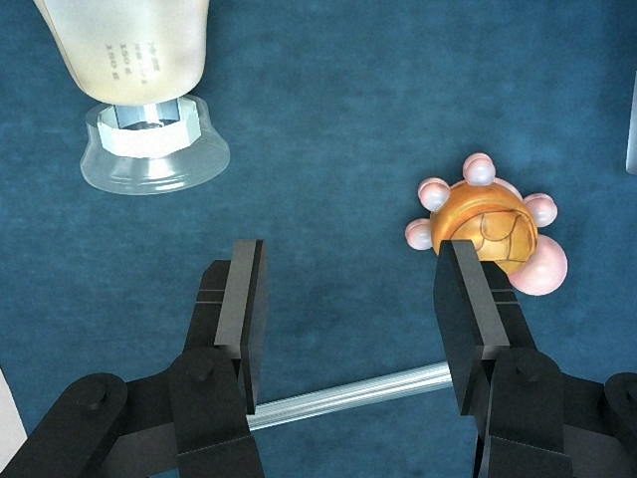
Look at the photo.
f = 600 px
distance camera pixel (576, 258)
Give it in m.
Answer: about 0.319 meters
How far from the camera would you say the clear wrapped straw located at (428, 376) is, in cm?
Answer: about 35.0 centimeters
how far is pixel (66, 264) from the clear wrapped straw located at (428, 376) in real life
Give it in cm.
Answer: about 20.8 centimeters
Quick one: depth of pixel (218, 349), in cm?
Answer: about 11.9 centimeters
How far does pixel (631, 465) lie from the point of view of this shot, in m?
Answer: about 0.109 meters
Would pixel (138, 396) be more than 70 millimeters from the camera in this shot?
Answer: yes
